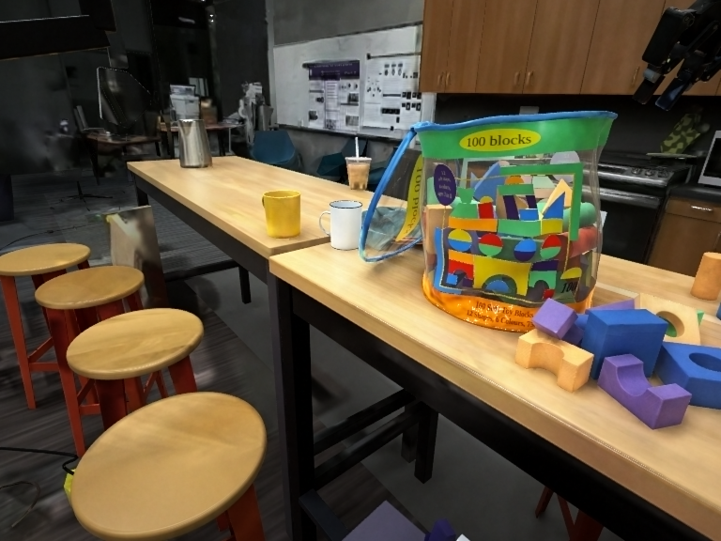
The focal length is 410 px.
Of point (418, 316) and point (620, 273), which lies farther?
point (620, 273)

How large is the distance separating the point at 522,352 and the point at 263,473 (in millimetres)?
1379

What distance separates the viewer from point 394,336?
0.60 m

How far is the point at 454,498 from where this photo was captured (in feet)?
4.88

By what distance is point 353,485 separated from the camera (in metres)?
1.53

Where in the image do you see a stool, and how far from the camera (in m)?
[129,337], 1.140 m

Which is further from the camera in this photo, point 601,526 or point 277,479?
point 277,479

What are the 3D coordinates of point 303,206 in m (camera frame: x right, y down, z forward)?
(-0.182, -0.206, 1.304)

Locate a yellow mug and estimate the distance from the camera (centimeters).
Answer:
(284, 206), 95.3 centimeters

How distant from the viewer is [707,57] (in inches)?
20.28

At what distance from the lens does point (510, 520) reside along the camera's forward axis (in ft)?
4.64

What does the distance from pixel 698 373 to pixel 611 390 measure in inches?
3.54

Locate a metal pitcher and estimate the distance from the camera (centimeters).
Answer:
[195, 140], 194.4 centimeters

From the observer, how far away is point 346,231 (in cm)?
89.7

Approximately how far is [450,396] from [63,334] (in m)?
1.47

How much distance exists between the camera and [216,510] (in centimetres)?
67.2

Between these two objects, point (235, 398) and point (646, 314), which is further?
point (235, 398)

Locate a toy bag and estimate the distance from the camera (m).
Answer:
(527, 252), 0.548 m

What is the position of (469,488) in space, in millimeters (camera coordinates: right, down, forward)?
(409, 816, 1525)

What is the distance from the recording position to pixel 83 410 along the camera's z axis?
1562 millimetres

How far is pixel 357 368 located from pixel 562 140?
71.82 inches
